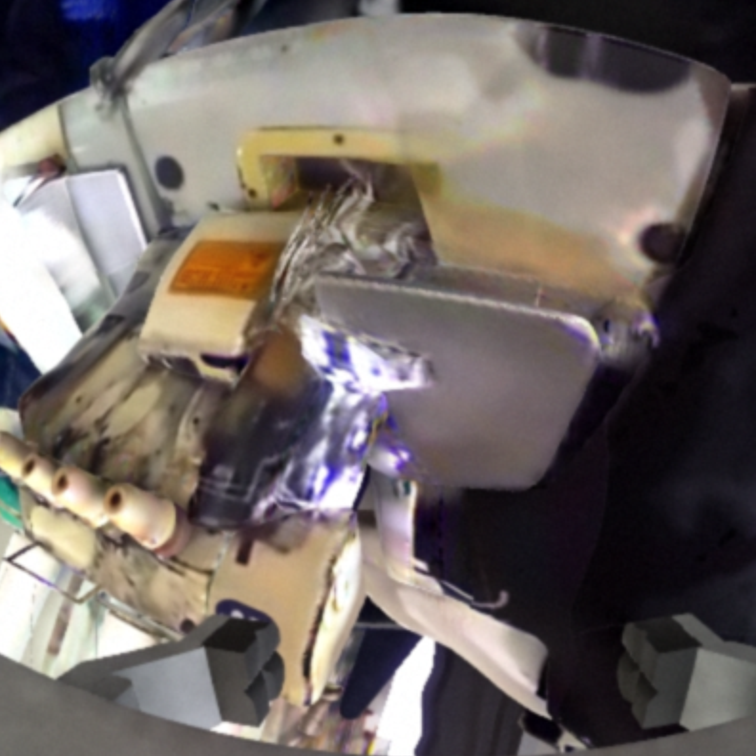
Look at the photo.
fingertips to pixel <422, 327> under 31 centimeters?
yes

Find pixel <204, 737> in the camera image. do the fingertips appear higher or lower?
The fingertips are higher in the camera image.

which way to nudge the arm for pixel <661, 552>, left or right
It's right for pixel <661, 552>.

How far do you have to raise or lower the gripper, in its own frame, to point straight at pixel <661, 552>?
Go 3.4 centimeters down.

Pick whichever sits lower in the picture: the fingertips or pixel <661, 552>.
The fingertips are lower in the picture.

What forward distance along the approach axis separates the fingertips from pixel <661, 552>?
Approx. 16.8 centimeters.

